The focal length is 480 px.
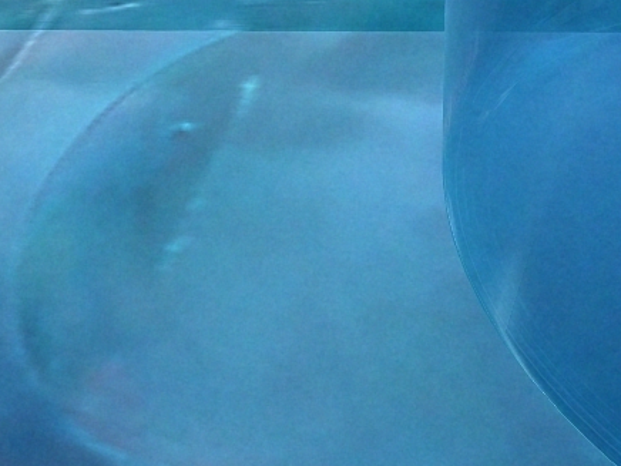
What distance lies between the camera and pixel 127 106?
7.48 inches

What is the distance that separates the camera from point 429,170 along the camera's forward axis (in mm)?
140

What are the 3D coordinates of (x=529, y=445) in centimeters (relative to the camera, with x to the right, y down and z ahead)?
(4.5, 4.3, 9.9)

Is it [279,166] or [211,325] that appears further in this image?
[279,166]

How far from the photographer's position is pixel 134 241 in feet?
0.499

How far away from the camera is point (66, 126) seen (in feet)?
0.631

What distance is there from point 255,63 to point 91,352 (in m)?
0.118

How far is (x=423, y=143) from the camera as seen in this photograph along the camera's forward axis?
145 mm

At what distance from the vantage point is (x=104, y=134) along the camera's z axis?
0.603ft

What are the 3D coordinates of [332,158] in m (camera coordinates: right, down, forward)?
(0.007, -0.024, 0.151)

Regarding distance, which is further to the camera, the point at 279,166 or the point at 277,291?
the point at 279,166

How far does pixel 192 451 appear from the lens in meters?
0.115

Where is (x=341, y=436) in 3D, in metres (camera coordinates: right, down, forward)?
(0.007, 0.044, 0.109)

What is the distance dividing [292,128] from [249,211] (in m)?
0.035

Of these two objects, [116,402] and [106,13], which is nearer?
[116,402]

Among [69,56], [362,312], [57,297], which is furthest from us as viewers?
[69,56]

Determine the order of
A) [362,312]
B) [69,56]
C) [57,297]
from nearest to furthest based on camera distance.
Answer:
1. [362,312]
2. [57,297]
3. [69,56]

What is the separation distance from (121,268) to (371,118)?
0.300 ft

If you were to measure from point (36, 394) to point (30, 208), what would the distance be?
0.069 meters

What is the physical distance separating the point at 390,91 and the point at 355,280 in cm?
7.1

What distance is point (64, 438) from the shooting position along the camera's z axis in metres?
0.124

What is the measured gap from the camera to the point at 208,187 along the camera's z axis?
15.7cm

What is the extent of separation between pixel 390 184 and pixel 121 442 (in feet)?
0.316
